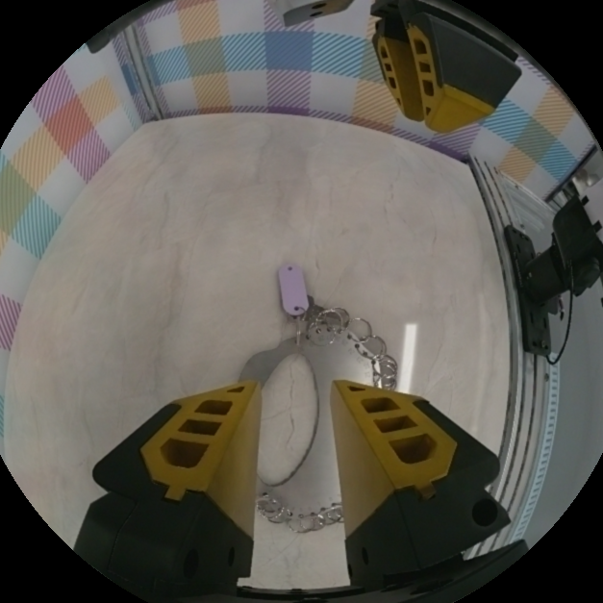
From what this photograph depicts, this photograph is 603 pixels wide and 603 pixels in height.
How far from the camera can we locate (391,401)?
6.5 centimetres

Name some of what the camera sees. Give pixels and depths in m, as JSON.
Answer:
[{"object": "grey metal plate", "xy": [331, 363], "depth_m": 0.180}]

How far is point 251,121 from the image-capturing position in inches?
12.23

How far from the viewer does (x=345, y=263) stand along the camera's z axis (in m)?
0.22

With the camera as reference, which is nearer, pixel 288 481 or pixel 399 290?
pixel 288 481

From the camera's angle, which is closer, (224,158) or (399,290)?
(399,290)

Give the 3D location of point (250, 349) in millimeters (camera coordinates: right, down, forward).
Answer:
(-42, 40, 185)

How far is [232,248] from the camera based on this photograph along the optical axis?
218 mm

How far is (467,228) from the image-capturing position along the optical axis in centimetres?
24.7

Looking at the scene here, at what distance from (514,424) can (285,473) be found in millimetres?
261

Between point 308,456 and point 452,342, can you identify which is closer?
point 308,456

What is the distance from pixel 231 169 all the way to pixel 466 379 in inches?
14.37

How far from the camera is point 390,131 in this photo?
0.37 meters

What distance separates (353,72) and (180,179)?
0.36m

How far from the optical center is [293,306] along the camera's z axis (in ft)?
0.63

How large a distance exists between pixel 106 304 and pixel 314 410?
0.24m

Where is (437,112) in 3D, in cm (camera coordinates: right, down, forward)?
(6.8, -9.5, 7.5)

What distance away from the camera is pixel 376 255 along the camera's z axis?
0.727ft
